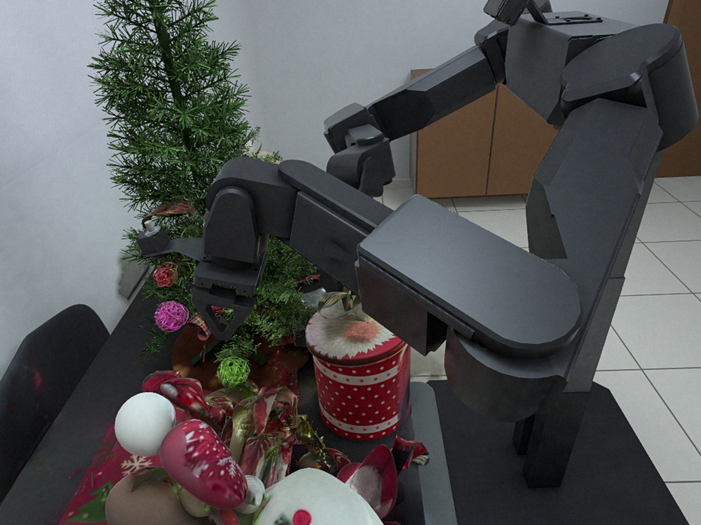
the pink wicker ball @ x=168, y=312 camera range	0.700 m.
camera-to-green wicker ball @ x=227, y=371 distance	0.723 m.
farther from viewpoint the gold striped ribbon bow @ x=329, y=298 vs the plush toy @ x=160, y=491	The gold striped ribbon bow.
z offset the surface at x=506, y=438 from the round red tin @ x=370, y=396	0.630 m.
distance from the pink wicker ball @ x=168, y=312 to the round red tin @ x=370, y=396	0.323 m.
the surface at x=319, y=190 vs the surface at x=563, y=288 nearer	The surface at x=563, y=288.
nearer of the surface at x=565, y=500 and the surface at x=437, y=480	The surface at x=437, y=480.
